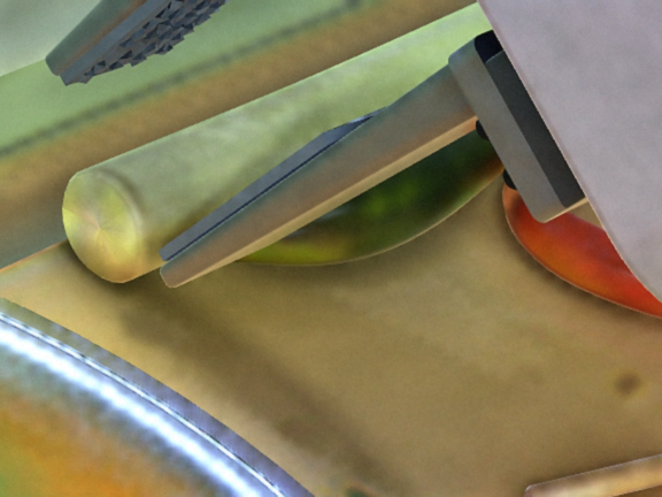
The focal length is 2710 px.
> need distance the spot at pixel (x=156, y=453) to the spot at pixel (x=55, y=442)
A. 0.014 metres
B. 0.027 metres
A.
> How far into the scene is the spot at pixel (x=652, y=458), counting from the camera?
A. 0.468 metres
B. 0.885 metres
A.
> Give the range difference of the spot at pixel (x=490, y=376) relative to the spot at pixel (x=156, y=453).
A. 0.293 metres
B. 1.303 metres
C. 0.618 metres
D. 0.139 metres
D.
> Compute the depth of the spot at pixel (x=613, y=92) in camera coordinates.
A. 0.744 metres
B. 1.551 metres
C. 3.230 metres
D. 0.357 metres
D.
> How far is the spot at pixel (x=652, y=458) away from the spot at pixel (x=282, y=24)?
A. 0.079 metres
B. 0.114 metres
B.
